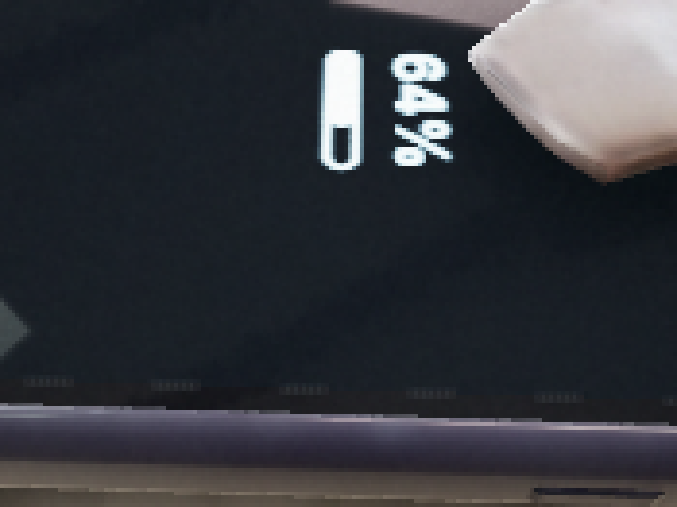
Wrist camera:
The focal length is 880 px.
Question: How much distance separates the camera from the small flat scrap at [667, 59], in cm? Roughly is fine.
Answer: 9

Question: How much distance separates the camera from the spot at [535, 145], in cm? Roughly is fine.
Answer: 10

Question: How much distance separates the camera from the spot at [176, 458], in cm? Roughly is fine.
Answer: 8

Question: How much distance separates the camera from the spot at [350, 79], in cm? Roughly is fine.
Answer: 10

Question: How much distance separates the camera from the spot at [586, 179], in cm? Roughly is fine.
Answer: 9

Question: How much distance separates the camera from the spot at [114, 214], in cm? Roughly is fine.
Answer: 9

